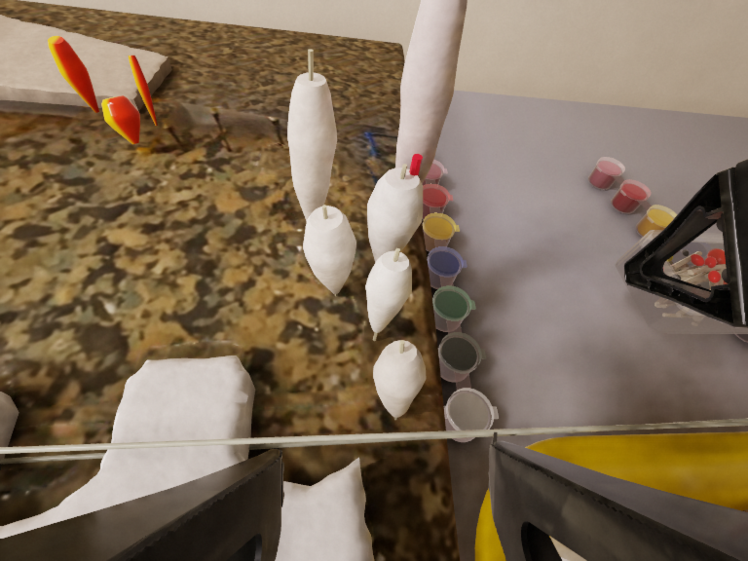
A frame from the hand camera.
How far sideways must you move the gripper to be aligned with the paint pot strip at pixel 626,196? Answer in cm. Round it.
Right 20cm
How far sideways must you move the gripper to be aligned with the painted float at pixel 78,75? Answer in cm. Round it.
Left 16cm
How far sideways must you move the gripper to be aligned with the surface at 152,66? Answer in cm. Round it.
Left 16cm
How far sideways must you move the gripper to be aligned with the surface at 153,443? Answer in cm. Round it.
Left 7cm
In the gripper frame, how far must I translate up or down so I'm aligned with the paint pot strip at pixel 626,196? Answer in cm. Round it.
Up 9cm
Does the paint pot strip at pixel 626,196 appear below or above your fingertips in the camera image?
Above
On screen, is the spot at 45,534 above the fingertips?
No
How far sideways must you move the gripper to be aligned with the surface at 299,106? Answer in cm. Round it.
Left 3cm
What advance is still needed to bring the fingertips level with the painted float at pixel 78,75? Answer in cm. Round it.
13cm
